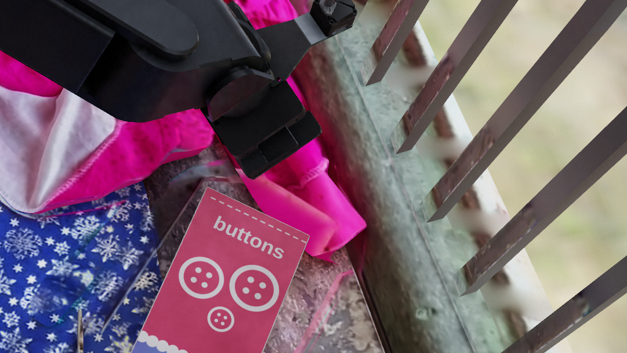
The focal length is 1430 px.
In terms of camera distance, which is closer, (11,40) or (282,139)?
(11,40)

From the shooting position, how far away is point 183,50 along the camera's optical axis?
3.044ft

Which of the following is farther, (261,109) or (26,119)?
(26,119)

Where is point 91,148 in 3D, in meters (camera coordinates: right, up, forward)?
(-0.175, 0.022, 1.129)

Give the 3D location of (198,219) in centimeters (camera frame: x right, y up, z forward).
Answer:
(-8.8, -3.3, 109.2)

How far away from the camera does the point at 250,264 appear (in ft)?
3.564

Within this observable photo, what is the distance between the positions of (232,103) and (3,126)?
0.768 ft

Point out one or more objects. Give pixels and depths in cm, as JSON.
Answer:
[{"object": "thin metal rod", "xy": [79, 343], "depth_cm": 107.8}]

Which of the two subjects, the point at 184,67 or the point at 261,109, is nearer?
the point at 184,67

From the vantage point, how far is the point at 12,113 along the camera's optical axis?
3.781ft

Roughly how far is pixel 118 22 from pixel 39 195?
0.828ft

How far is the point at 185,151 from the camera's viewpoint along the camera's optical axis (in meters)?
1.155

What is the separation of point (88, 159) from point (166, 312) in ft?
0.502

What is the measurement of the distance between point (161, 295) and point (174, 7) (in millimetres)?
228

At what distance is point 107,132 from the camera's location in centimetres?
113.4

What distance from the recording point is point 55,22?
91.6 cm

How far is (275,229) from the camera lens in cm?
110.6

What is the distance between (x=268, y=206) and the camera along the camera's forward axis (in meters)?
1.157
